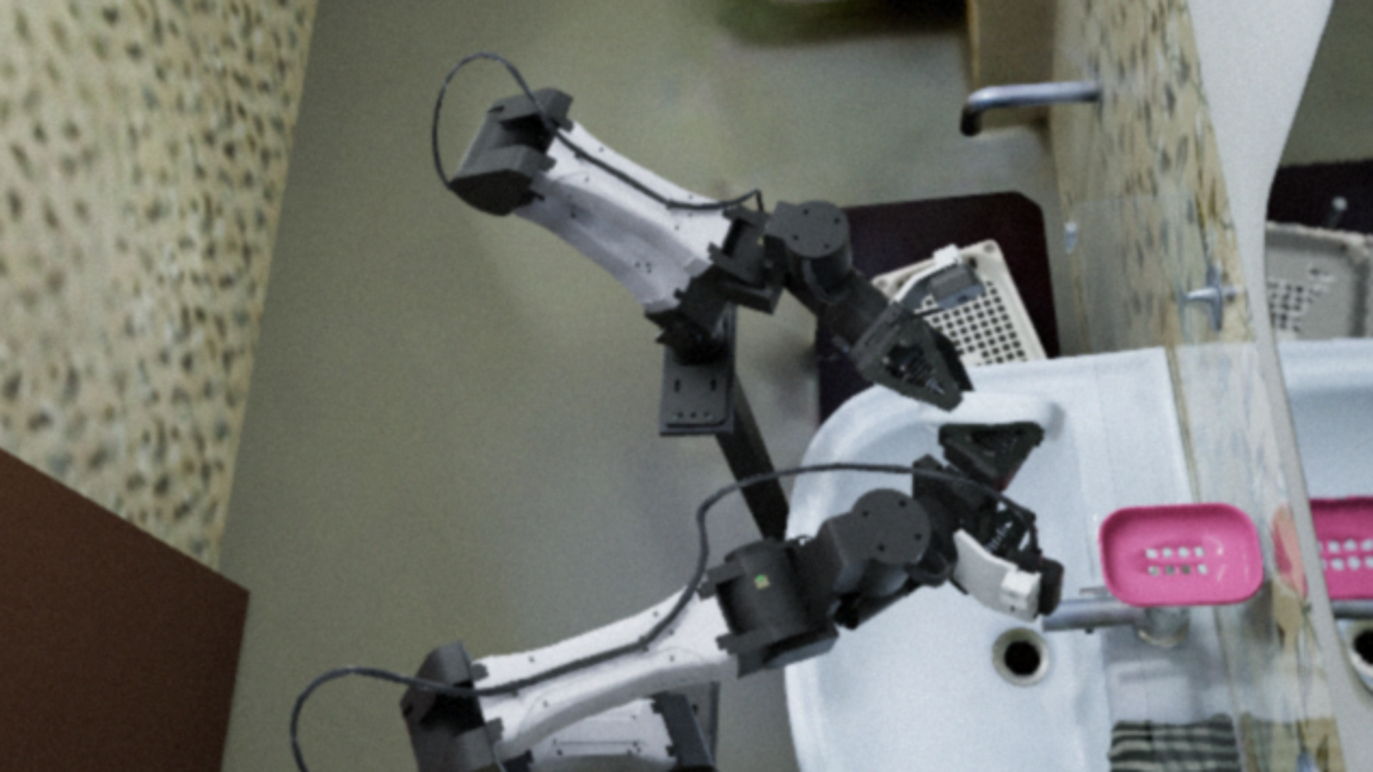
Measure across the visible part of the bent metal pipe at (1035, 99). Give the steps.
Actual size ≈ 18.2 cm
Edges: (960, 116), (1100, 86)
Apparent size = √((1100 − 960)² + (116 − 86)²) = 143 px
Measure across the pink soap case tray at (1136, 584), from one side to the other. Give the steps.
Actual size ≈ 8.4 cm
Edges: (1179, 504), (1183, 607)
Apparent size = √((1183 − 1179)² + (607 − 504)²) = 103 px
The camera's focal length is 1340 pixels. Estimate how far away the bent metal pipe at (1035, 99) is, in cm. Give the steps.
Distance from the camera = focal length × actual size ÷ apparent size = 1340 × 18.2 ÷ 143 = 170.5 cm
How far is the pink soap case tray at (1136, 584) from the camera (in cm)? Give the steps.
Distance from the camera = focal length × actual size ÷ apparent size = 1340 × 8.4 ÷ 103 = 109.3 cm
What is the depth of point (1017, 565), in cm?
98.2
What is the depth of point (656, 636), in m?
0.94
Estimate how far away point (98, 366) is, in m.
2.11
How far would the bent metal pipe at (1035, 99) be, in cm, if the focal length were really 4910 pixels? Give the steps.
Distance from the camera = focal length × actual size ÷ apparent size = 4910 × 18.2 ÷ 143 = 624.9 cm
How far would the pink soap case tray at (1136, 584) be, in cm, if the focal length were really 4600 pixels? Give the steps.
Distance from the camera = focal length × actual size ÷ apparent size = 4600 × 8.4 ÷ 103 = 375.1 cm
